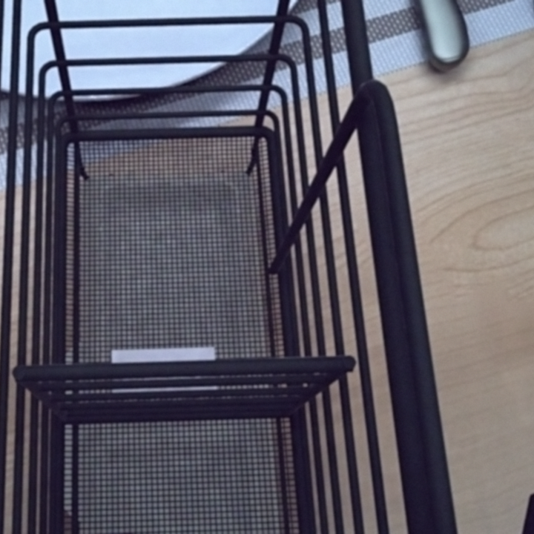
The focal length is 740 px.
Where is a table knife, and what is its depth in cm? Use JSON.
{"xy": [446, 41], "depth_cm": 29.4}
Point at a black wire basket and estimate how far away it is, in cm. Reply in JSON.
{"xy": [124, 394], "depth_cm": 18.7}
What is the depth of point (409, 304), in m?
0.12
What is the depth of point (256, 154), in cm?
26.1
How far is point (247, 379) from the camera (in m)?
0.17
